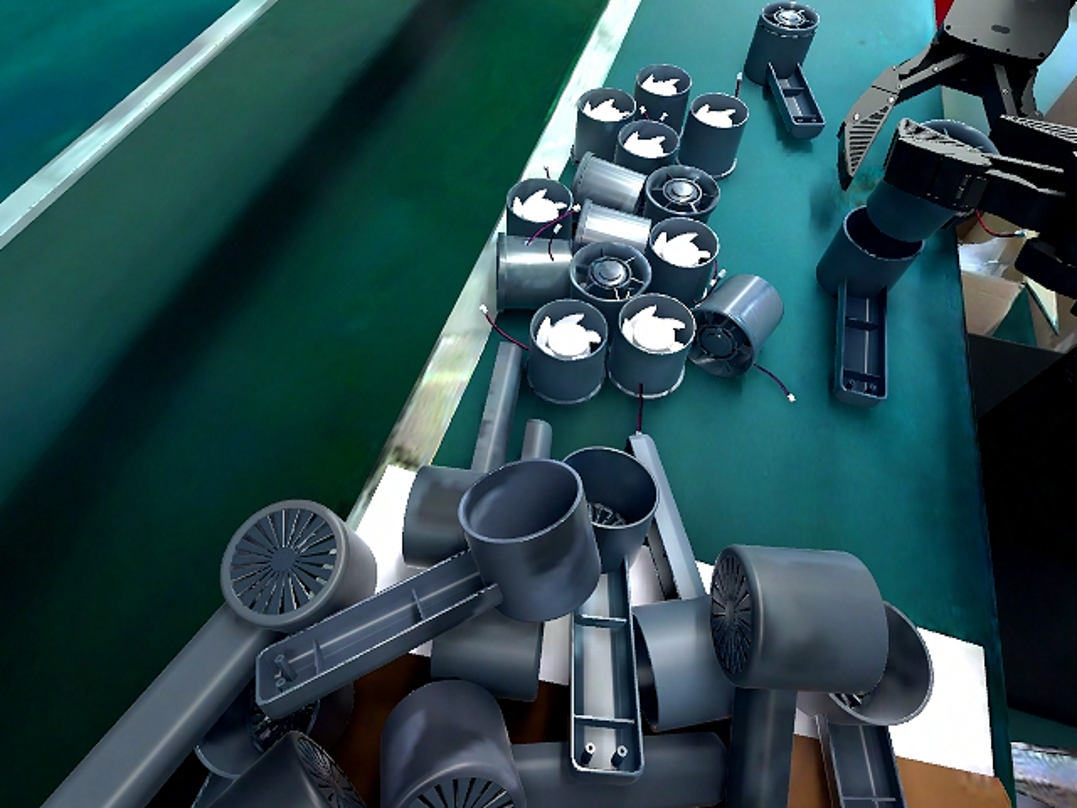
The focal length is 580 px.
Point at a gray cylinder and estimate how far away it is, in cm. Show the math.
Pixel: (547, 276)
Edge pixels: (496, 257), (571, 257)
Size in pixels = 571 - 496 = 75 px
Physical size ~ 5.6 cm
Depth = focal length * physical size / size in pixels = 580 * 5.6 / 75 = 43.3 cm
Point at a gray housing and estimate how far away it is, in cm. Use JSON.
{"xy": [860, 352], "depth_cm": 44.2}
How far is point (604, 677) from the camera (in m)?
0.291
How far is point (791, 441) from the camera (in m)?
0.413
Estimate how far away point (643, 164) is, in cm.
49.5
